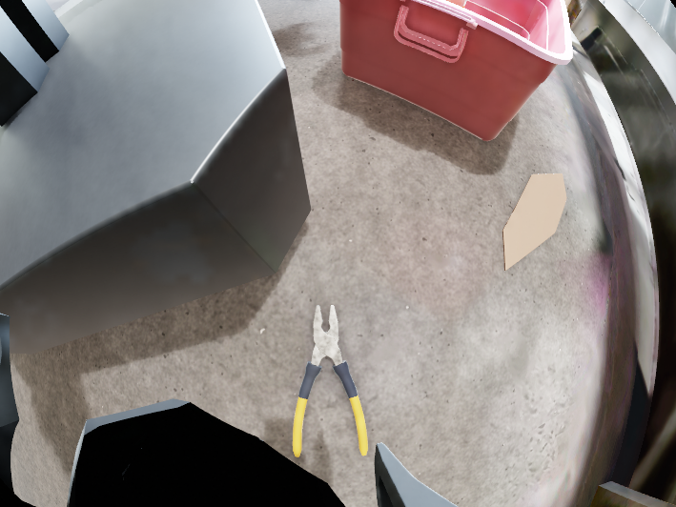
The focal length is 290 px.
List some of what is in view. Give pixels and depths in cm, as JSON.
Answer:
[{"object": "pink plastic tub", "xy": [410, 50], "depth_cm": 32.8}, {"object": "yellow handled pliers", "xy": [324, 339], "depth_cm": 32.4}]

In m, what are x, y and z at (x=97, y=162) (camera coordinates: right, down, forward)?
(-0.146, -0.056, 0.129)

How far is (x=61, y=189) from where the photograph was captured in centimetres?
12.5

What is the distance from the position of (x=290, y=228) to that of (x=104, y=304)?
0.21 metres

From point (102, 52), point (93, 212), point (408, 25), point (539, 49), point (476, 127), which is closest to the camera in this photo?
point (93, 212)

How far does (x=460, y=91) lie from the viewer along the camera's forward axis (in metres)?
0.35

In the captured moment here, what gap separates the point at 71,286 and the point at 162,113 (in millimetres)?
150

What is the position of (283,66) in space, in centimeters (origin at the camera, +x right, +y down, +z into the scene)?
(-3.2, -11.1, 14.6)

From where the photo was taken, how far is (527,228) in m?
0.38

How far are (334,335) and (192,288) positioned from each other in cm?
16.6

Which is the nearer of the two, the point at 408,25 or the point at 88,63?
the point at 88,63

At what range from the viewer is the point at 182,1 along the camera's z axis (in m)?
0.18

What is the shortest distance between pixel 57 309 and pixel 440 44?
50.3 centimetres

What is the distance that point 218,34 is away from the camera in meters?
0.16

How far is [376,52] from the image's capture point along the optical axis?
14.34 inches

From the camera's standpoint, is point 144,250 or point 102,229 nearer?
point 102,229

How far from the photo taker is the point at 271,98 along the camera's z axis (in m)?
0.15

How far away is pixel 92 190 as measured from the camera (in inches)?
4.87
